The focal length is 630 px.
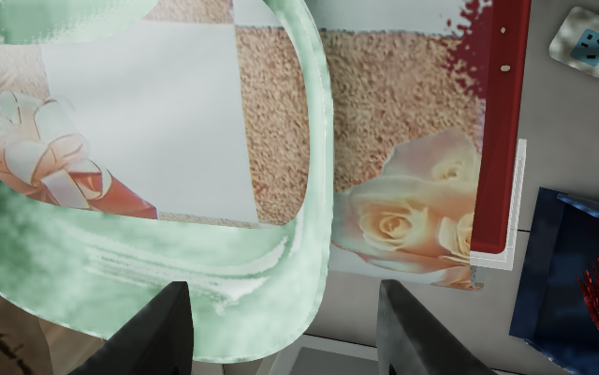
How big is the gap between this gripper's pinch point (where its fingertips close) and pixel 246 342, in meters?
0.095

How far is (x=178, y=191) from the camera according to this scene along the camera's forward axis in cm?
20.5

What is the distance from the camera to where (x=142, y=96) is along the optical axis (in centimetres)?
19.1

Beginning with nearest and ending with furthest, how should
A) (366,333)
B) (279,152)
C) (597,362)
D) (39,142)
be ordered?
(279,152) < (39,142) < (597,362) < (366,333)

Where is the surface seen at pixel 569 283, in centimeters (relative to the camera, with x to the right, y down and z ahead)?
(34.6, 12.3, 81.2)

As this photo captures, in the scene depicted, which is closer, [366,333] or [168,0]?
[168,0]

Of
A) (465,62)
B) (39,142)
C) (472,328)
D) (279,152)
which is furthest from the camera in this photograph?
(472,328)

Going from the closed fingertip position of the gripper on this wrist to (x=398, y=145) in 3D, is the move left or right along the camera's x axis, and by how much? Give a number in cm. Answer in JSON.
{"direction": "right", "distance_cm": 2.9}

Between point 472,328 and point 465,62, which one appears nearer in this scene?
point 465,62

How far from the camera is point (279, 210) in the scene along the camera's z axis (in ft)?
0.646

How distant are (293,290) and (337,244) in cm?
2.0

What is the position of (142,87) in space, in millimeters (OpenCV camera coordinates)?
(-47, -30, 190)

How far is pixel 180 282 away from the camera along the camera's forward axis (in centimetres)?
11.0

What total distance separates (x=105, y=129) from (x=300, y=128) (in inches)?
2.61

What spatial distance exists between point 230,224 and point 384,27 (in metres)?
0.085

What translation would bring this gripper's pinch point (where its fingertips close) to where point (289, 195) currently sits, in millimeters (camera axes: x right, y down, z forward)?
(0, -19, 76)

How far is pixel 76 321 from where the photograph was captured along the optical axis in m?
0.222

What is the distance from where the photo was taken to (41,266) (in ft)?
0.767

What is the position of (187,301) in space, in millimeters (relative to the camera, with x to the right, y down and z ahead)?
(-20, 20, 111)

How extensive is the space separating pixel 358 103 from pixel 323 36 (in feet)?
0.066

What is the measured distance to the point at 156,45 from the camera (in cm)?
18.2

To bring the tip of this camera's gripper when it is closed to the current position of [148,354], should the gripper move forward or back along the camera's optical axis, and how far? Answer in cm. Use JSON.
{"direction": "back", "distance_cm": 3.2}

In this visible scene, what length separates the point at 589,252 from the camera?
782 millimetres

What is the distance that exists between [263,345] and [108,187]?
7.4cm

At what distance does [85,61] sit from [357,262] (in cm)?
10.7

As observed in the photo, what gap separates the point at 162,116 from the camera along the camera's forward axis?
19.2 cm

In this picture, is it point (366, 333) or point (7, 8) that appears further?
point (366, 333)
